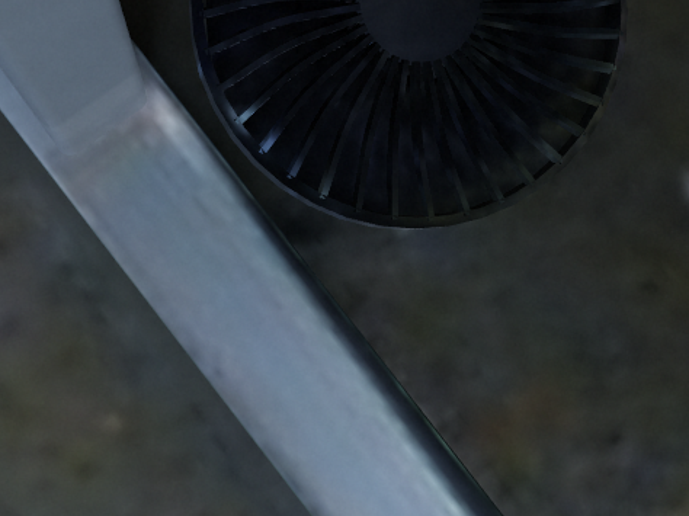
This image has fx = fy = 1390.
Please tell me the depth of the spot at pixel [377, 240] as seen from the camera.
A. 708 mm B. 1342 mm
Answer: A.
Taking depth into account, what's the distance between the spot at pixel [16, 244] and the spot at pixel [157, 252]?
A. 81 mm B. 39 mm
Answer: A.
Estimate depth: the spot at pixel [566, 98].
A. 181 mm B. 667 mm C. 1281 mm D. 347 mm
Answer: B.
